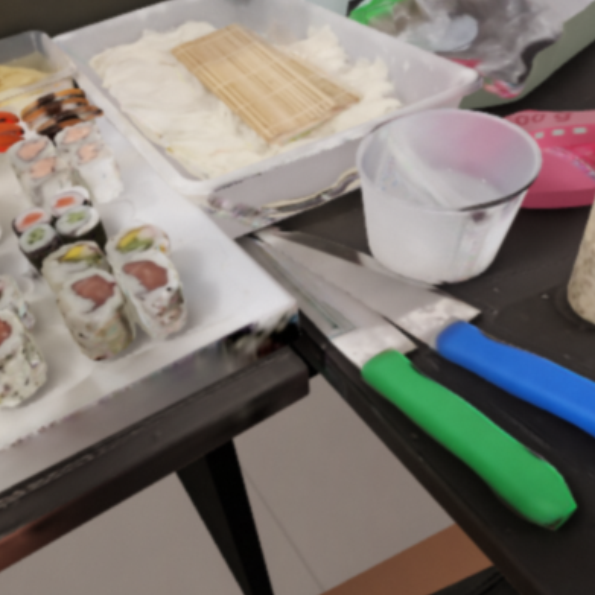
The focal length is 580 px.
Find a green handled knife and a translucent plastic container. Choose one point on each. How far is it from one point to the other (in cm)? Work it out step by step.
Green handled knife: pixel (515, 487), depth ~ 30.7 cm
Translucent plastic container: pixel (446, 194), depth ~ 50.0 cm
Gap across the image ~ 19.8 cm
Depth gap = 50.0 - 30.7 = 19.3 cm
Distance = sqrt(gap across the image**2 + depth gap**2) = sqrt(19.8**2 + 19.3**2) = 27.7 cm
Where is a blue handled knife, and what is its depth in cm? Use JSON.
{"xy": [428, 308], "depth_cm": 42.2}
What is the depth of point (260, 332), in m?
0.38
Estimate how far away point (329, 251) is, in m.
0.48
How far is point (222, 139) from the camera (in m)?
0.60
